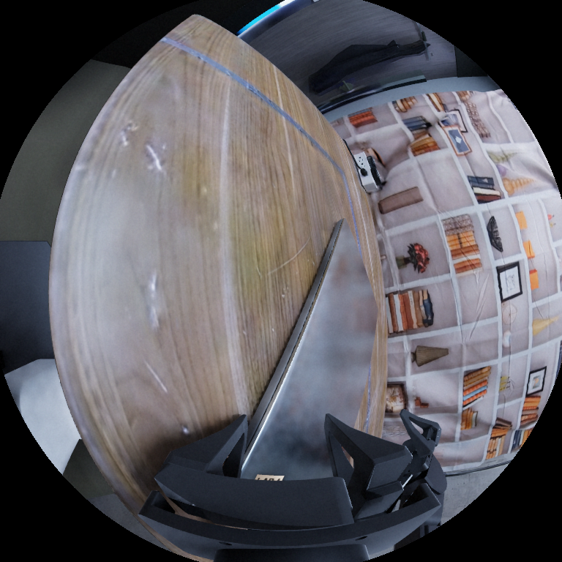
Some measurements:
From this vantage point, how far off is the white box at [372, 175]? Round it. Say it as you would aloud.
fifty-seven centimetres
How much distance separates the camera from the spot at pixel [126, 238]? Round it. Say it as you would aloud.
eight centimetres
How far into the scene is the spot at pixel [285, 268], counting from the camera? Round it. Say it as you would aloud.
nineteen centimetres
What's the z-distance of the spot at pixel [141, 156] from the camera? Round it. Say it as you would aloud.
nine centimetres
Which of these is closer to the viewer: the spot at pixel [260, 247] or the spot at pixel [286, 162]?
the spot at pixel [260, 247]
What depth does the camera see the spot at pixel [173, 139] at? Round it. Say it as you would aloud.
eleven centimetres
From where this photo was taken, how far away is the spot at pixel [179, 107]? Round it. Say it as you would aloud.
eleven centimetres
